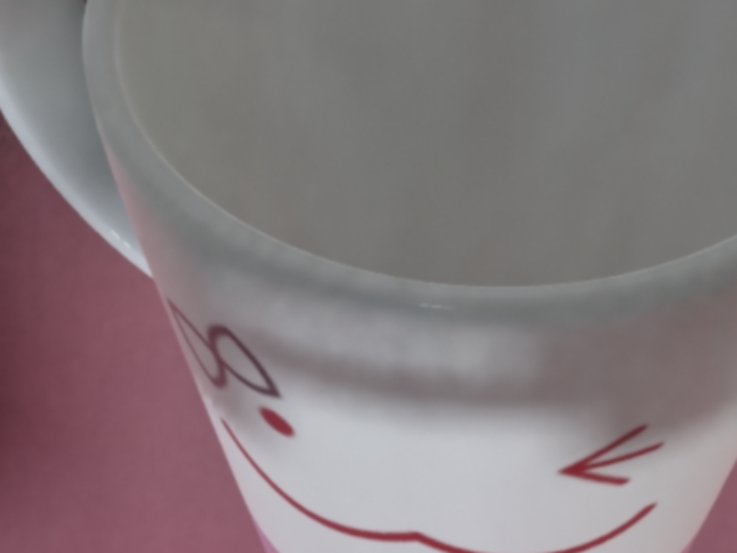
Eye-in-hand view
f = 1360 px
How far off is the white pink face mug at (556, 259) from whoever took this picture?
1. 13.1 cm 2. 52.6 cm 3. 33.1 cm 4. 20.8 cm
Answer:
4. 20.8 cm
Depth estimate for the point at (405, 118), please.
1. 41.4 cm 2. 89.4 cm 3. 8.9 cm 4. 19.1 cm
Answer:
4. 19.1 cm
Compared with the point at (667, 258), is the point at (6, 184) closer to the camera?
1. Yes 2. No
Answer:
2. No
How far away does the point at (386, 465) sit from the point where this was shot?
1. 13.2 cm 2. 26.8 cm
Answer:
1. 13.2 cm
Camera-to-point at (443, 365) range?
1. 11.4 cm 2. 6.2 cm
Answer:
1. 11.4 cm
